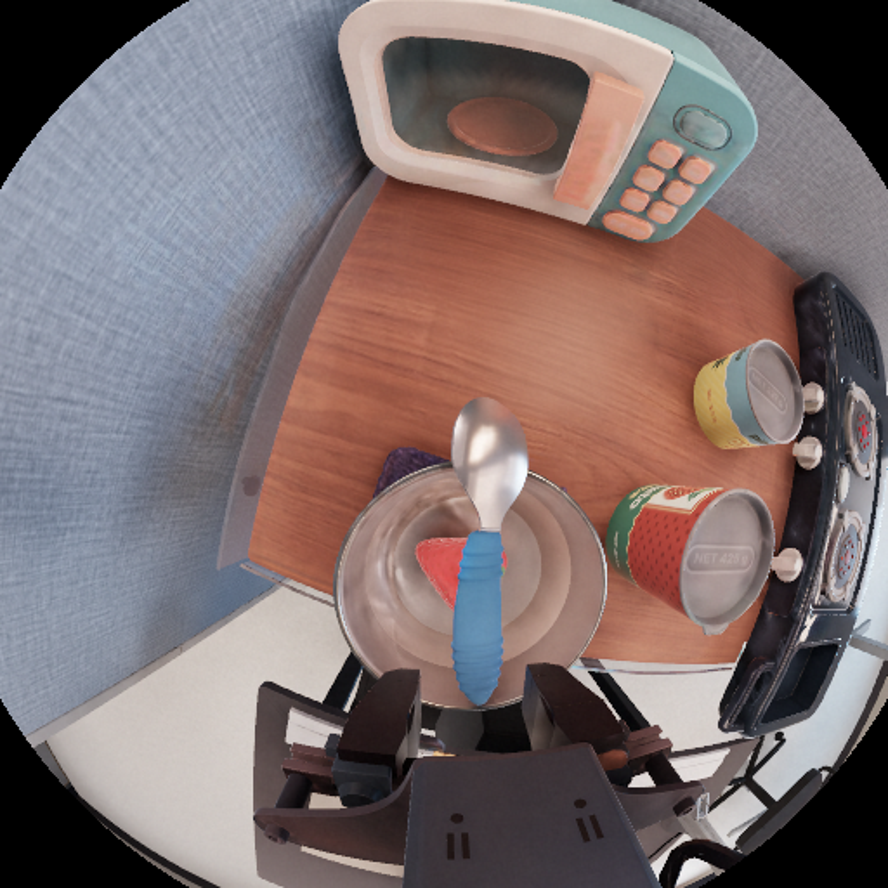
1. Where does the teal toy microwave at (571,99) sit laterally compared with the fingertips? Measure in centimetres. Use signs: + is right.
5.9
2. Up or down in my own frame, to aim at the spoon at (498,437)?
up
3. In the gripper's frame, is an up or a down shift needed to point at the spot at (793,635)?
down
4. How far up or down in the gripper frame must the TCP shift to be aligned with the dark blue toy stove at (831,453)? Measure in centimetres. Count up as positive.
7.6
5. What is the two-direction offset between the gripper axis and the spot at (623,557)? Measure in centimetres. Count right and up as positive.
[9.0, 2.1]
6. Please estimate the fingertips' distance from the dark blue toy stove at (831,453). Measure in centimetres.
31.0
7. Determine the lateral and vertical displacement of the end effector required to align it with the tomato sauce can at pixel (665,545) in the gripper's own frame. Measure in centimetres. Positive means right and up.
[9.0, 3.8]
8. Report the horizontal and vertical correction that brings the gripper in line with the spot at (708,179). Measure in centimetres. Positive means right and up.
[14.5, 23.8]
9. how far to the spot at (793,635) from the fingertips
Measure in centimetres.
26.8
